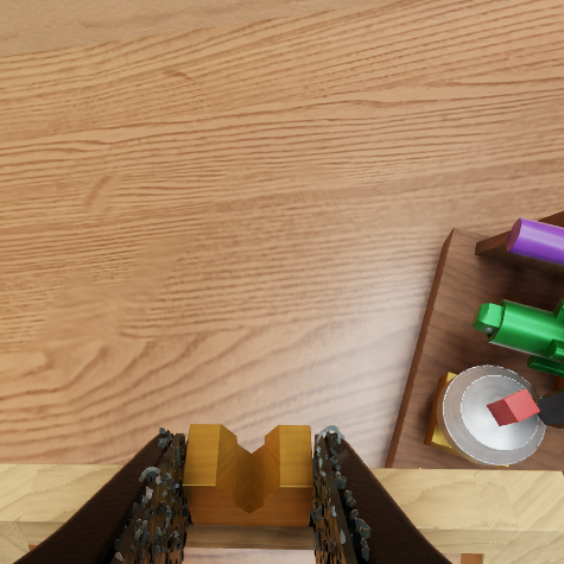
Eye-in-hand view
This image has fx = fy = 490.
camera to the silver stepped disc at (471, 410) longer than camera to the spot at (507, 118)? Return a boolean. False
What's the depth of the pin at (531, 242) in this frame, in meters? 0.196
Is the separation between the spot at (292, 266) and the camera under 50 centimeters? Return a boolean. True
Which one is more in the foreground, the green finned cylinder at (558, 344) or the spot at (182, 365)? green finned cylinder at (558, 344)
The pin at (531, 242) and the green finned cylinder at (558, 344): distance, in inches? 1.7
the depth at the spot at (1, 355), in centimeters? 29.8
